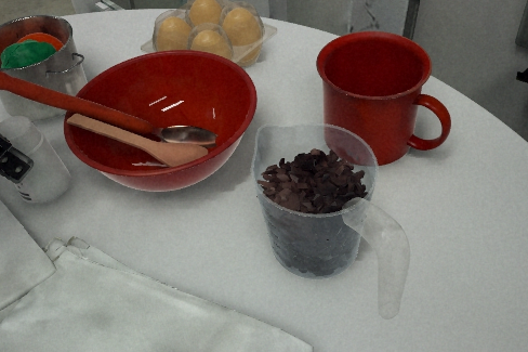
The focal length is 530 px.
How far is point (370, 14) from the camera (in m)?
1.028
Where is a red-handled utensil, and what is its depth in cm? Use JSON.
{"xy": [51, 99], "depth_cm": 43.6}
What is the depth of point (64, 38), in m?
0.557
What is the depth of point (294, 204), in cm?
35.5
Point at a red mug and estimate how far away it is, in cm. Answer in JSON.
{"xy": [374, 86], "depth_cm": 48.6}
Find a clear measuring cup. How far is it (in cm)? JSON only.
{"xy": [299, 243], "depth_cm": 34.3}
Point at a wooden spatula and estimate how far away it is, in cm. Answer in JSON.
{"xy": [188, 153], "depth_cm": 46.3}
